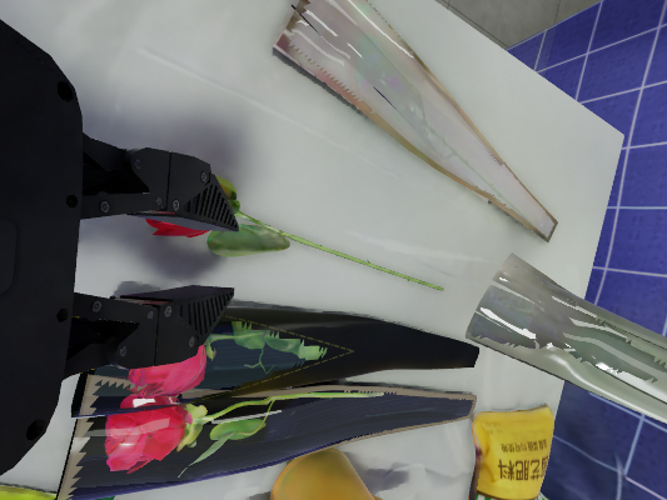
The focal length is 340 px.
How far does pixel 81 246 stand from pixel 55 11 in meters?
0.169

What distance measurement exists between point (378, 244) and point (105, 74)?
282 mm

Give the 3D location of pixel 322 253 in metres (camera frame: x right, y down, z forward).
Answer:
(-0.011, 0.003, 0.343)

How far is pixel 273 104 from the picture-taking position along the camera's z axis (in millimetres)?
307

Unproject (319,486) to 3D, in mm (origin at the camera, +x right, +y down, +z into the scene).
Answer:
(-13, 221, 312)

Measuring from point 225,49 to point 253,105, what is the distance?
0.160ft

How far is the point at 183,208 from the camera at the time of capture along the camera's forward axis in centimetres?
14.5

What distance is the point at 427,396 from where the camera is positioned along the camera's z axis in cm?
40.6

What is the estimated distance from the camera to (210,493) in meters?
0.319

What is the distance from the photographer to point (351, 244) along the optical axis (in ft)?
1.167

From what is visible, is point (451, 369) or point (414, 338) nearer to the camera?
point (414, 338)

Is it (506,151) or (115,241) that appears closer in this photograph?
(115,241)

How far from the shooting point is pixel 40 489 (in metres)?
0.261

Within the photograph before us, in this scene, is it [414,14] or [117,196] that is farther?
[414,14]

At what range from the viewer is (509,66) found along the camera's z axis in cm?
42.6

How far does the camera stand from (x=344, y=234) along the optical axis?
351 millimetres

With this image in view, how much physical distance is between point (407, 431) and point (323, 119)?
14.85 inches
